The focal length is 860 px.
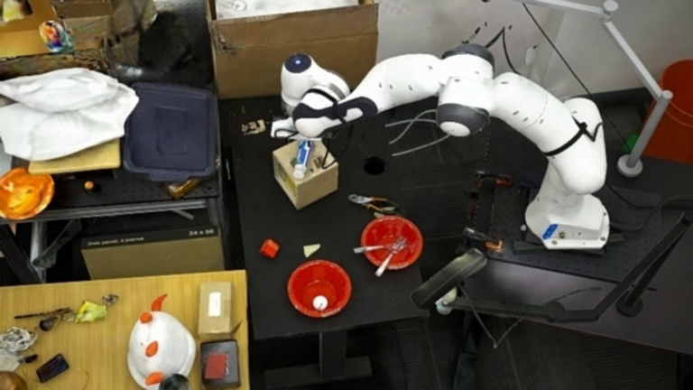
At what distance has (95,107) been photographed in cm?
248.1

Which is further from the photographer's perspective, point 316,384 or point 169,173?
point 316,384

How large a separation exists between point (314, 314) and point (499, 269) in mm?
515

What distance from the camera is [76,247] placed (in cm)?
334.1

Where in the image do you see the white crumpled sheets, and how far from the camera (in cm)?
(53, 130), 243.8 cm

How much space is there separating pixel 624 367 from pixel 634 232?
103.5cm

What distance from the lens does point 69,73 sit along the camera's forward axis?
247.6 centimetres

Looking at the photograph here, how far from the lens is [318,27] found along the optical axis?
2572 millimetres

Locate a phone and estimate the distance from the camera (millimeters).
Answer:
(62, 366), 2280 millimeters

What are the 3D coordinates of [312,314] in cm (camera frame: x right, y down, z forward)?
(-9.3, 32.7, 236.2)

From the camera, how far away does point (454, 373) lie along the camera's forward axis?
311.3 centimetres

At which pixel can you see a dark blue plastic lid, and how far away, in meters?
[184,144], 2.549 meters

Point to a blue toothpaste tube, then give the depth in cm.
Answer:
[302, 148], 251.3 cm

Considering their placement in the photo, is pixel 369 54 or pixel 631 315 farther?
pixel 369 54

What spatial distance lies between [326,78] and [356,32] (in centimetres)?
50.7

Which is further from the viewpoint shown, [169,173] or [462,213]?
[462,213]

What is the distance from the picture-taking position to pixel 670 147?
3.503 m

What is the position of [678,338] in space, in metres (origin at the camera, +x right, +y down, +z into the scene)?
(0.843, 0.366, 2.194)

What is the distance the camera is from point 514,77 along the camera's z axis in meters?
1.893

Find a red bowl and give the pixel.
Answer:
(317, 274)

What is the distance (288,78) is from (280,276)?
0.621 meters

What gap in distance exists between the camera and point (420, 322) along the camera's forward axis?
10.556ft

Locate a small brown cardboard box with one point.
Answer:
[220,325]
